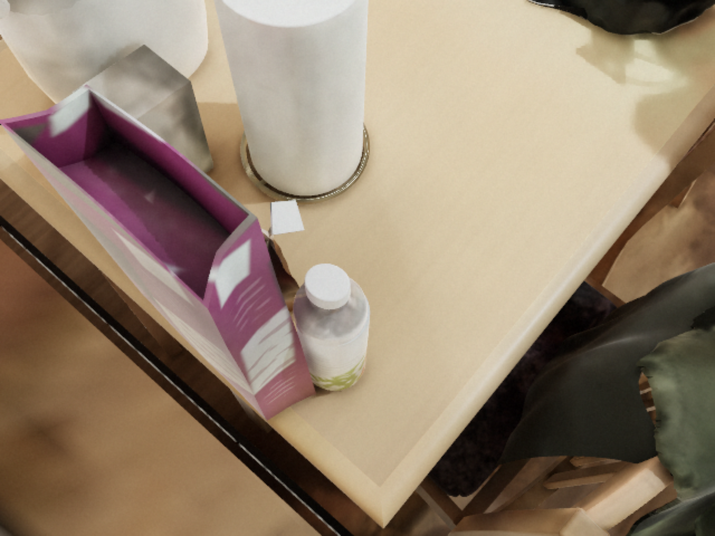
The camera is separated from the spot at <331, 511> by 143 cm.
The camera is separated from the paper towel holder at <358, 175> by 85 cm.
The camera is separated from the water bottle at <336, 360> by 65 cm.
The camera is separated from the purple package at <248, 333> by 55 cm.
The camera is separated from the spot at <562, 108> by 90 cm.
The camera is separated from the spot at <105, 95> by 73 cm.
